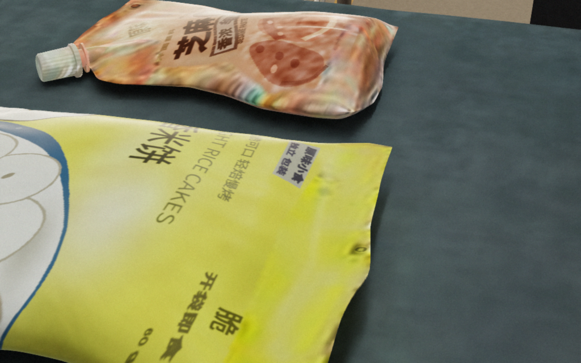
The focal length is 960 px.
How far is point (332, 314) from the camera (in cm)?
34.2
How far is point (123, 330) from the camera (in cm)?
32.8
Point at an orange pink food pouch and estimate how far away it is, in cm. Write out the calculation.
Pixel: (174, 41)
Edges: (74, 41), (383, 70)
Size in the image = √((383 - 74)² + (70 - 41)²) = 310 px
Physical size ≈ 18.8 cm
Distance from the camera = focal length × physical size / size in the image = 960 × 18.8 / 310 = 58.2 cm
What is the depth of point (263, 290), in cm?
35.1
